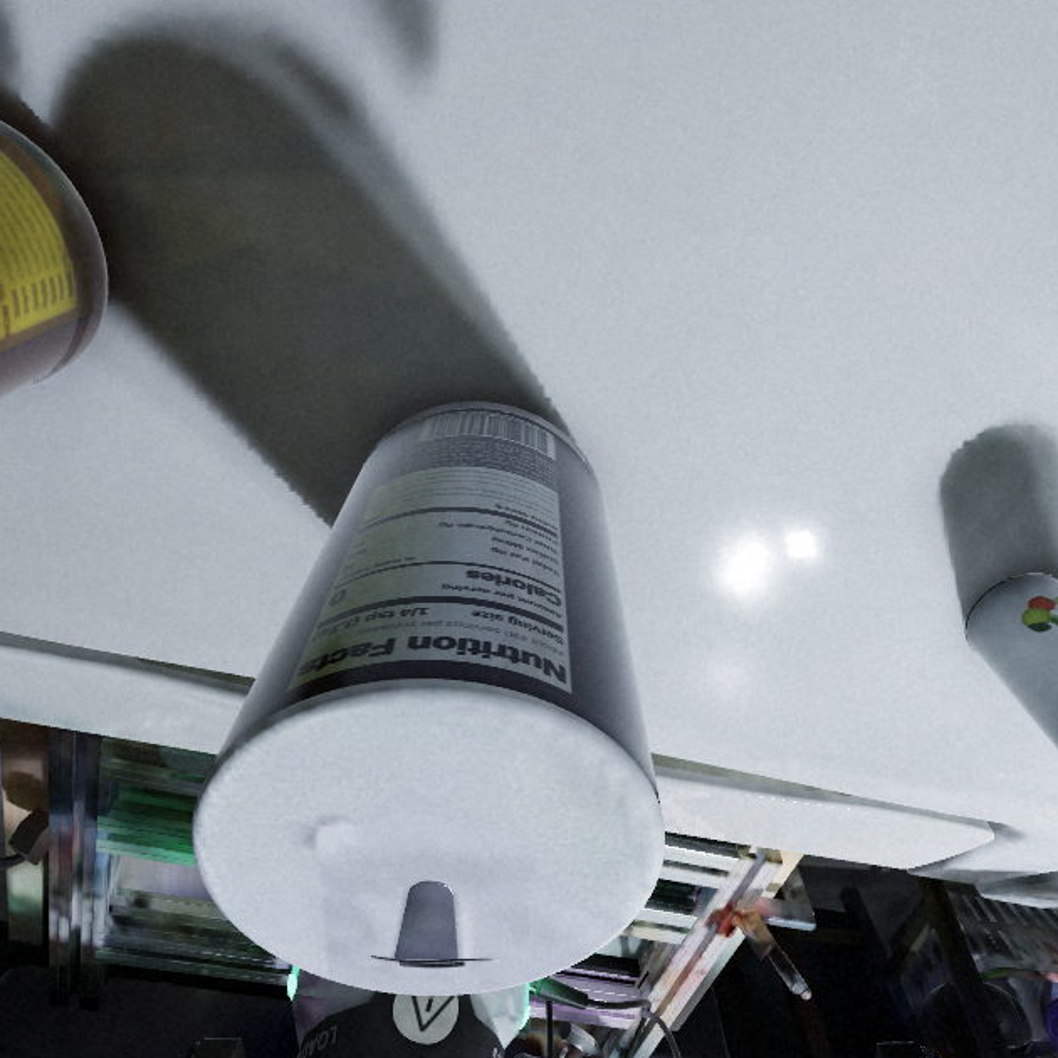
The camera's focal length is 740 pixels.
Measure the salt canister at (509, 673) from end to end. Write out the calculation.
True size ≈ 13.3 cm
Edges: (354, 985), (601, 491)
Apparent size = √((601 − 354)² + (985 − 491)²) = 552 px
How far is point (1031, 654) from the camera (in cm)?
25.3
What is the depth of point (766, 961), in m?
1.650
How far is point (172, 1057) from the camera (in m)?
0.592
